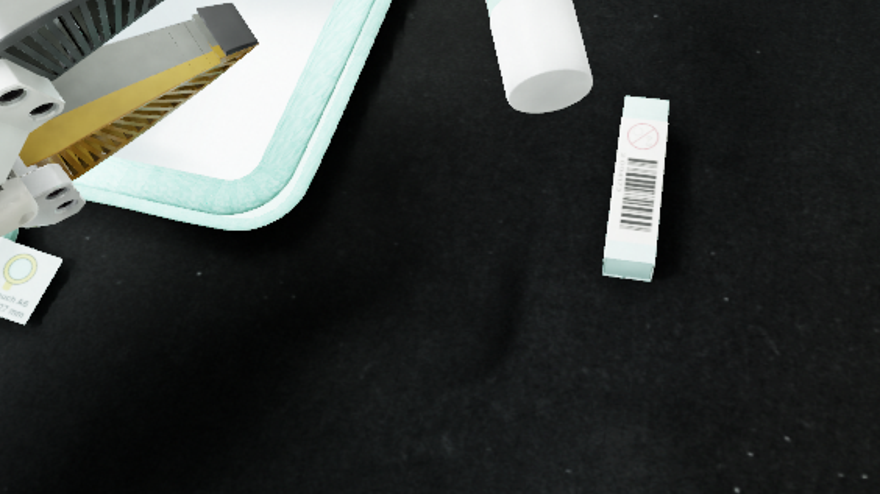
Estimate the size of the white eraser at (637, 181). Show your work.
Actual size ≈ 6.0 cm
Edge pixels: (627, 278), (647, 98)
Size in pixels = √((647 − 627)² + (278 − 98)²) = 181 px
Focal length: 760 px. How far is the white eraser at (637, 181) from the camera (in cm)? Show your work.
Depth = focal length × actual size / size in pixels = 760 × 6.0 / 181 = 25.2 cm
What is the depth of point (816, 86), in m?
0.27
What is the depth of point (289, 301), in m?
0.24
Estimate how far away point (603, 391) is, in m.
0.22
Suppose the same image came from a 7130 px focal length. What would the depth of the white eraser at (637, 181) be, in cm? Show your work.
Depth = focal length × actual size / size in pixels = 7130 × 6.0 / 181 = 236.4 cm
